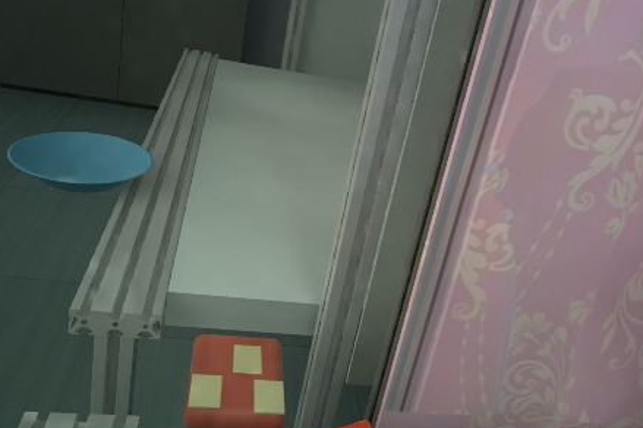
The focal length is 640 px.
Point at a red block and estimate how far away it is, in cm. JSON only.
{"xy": [218, 377], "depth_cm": 56.8}
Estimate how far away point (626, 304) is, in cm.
58.9
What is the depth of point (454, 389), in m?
0.598
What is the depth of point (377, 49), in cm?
62.0
